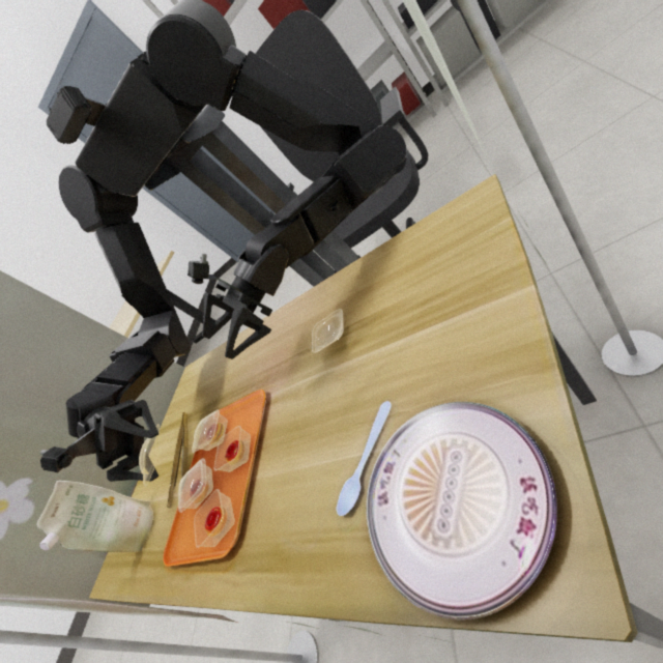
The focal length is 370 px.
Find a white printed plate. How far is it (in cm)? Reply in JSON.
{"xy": [448, 530], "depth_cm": 35.7}
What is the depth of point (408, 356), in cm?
52.4
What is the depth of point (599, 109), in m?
1.586
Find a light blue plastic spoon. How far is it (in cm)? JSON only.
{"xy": [347, 489], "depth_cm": 46.6}
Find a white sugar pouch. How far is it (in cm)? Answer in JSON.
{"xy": [132, 521], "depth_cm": 74.6}
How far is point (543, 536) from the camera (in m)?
0.295
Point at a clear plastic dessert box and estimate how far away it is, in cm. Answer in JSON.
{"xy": [201, 514], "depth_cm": 62.2}
